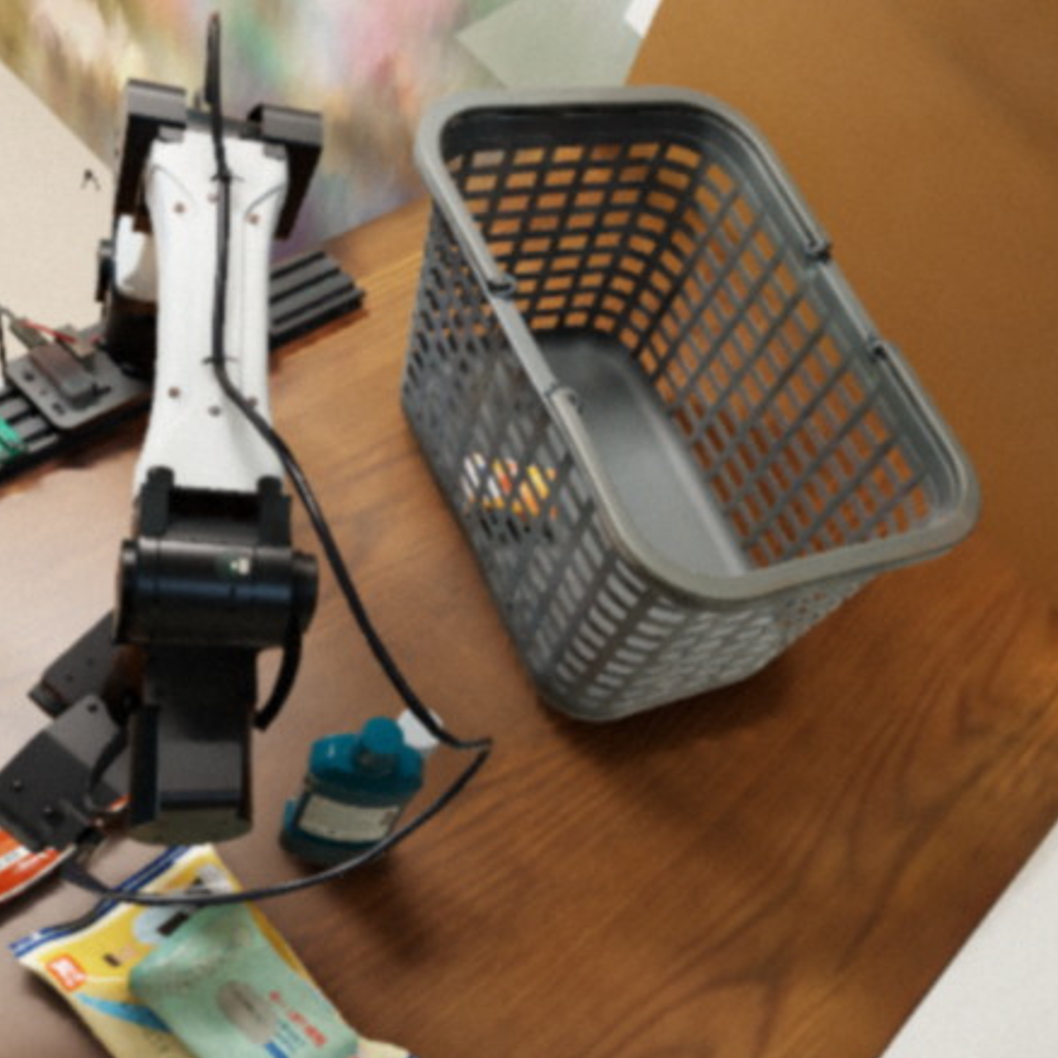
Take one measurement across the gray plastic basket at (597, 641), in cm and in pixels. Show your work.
Actual span ≈ 36.1 cm
Opposite edges: (434, 487), (830, 239)
Span in the image = √((830 − 434)² + (487 − 239)²) = 467 px
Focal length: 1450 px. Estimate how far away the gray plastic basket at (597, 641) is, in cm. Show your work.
Distance = focal length × actual span ÷ span in the image = 1450 × 36.1 ÷ 467 = 112.1 cm
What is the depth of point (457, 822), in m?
1.042
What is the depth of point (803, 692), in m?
1.229
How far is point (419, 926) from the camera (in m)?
0.990
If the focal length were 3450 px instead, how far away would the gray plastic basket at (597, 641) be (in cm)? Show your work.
Distance = focal length × actual span ÷ span in the image = 3450 × 36.1 ÷ 467 = 266.7 cm
